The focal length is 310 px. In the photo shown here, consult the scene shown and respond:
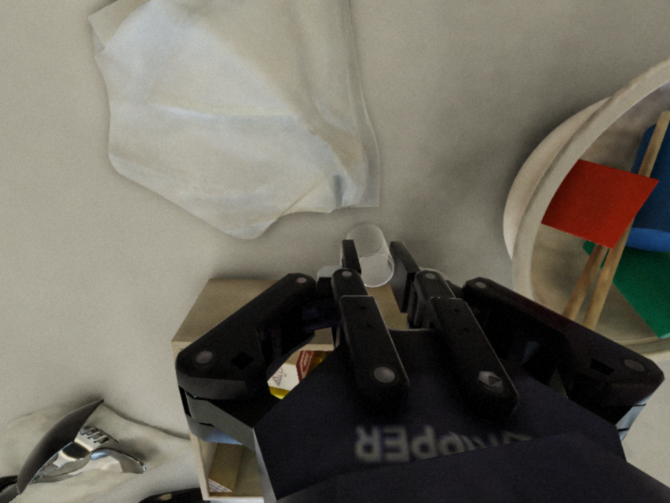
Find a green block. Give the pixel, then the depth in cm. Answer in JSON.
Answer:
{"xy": [659, 273], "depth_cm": 16.4}

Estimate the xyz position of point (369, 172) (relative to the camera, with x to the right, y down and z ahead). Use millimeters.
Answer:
(19, -45, 178)

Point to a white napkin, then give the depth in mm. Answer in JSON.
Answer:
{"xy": [287, 134], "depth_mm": 159}

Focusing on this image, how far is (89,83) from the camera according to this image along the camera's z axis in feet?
0.50

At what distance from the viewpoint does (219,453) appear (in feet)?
0.69

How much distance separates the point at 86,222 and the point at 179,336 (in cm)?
9.9

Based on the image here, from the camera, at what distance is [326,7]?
143mm

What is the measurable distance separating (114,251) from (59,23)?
11.7 cm

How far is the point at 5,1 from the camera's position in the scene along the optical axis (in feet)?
0.45

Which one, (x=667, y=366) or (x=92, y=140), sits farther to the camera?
(x=667, y=366)

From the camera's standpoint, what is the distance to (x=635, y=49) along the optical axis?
0.16m

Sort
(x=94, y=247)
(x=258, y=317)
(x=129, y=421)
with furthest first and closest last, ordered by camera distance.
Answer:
(x=129, y=421), (x=94, y=247), (x=258, y=317)

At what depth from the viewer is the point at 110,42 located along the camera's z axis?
0.14m

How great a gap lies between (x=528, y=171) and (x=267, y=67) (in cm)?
13.8

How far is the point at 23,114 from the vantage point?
6.18 inches

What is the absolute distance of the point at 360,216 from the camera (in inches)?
7.50

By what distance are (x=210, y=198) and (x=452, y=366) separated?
0.497 feet

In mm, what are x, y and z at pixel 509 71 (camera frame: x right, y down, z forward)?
(89, -92, 163)

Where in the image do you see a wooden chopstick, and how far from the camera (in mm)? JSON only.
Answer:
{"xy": [596, 253], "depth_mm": 171}
